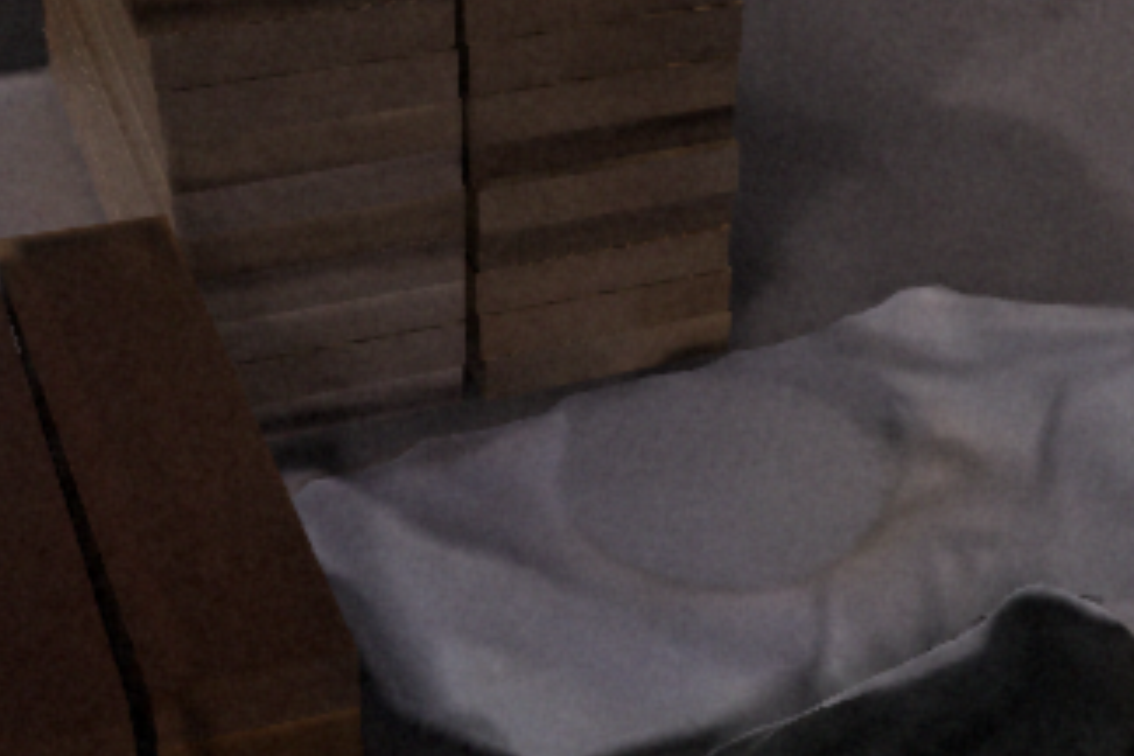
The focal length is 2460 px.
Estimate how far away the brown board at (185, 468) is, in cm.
57.5
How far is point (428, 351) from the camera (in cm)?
82.3
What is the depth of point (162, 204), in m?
0.77
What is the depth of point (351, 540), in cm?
77.9
